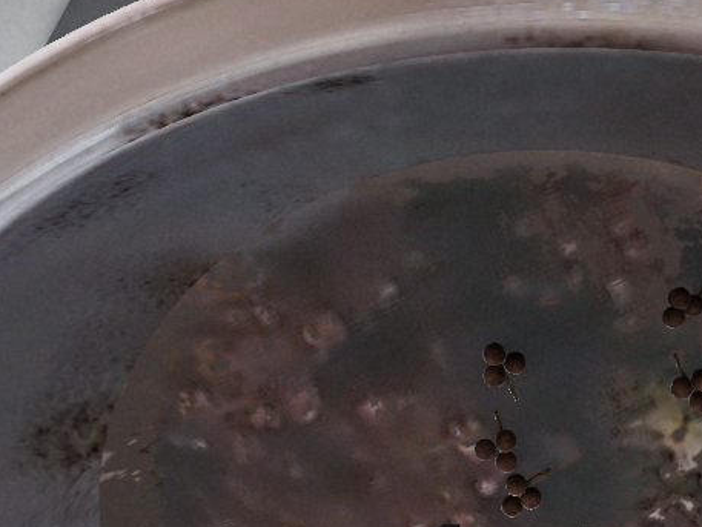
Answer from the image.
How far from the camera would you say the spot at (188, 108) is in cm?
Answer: Seen from the camera, the spot at (188, 108) lies at a depth of 8.7 centimeters.
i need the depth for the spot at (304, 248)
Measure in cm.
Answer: The camera is separated from the spot at (304, 248) by 15.5 centimeters.
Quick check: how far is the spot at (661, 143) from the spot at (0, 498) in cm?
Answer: Going straight from the spot at (661, 143) to the spot at (0, 498) covers 14.5 centimeters.
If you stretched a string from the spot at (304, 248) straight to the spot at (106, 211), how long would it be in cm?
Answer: In the real scene, the spot at (304, 248) and the spot at (106, 211) are separated by 5.0 centimeters, point to point.
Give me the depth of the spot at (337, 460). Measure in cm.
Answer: From the viewpoint of this photo, the spot at (337, 460) is 16.5 centimeters away.
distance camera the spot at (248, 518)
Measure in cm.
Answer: The distance from the camera to the spot at (248, 518) is 18.1 centimeters.
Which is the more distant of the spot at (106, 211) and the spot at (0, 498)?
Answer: Of the spot at (106, 211) and the spot at (0, 498), the one sitting further away is the spot at (0, 498).
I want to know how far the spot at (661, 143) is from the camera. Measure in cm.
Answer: The depth of the spot at (661, 143) is 11.9 centimeters.
